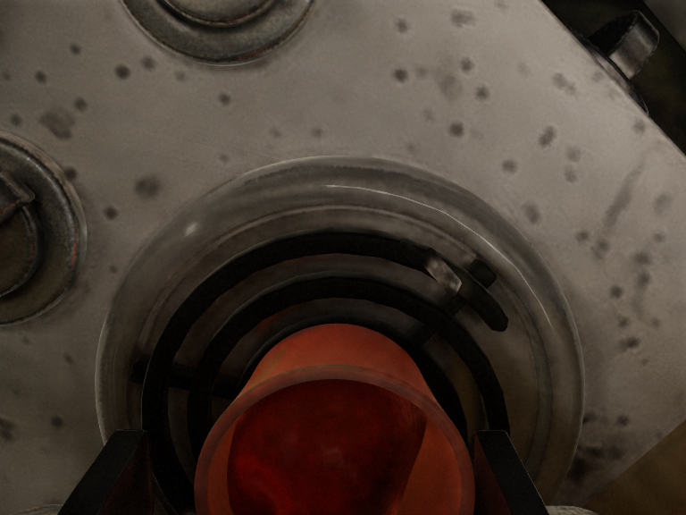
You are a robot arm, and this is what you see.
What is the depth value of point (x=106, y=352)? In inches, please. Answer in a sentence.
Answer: From the viewpoint of this photo, point (x=106, y=352) is 7.3 inches away.
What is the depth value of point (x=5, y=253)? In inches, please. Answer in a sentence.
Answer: From the viewpoint of this photo, point (x=5, y=253) is 7.0 inches away.
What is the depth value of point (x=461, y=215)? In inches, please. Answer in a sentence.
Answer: From the viewpoint of this photo, point (x=461, y=215) is 6.8 inches away.
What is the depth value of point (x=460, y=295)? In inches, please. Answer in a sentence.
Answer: From the viewpoint of this photo, point (x=460, y=295) is 6.8 inches away.
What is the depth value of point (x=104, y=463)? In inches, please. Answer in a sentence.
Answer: From the viewpoint of this photo, point (x=104, y=463) is 5.4 inches away.
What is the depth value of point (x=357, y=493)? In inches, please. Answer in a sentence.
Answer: From the viewpoint of this photo, point (x=357, y=493) is 5.1 inches away.
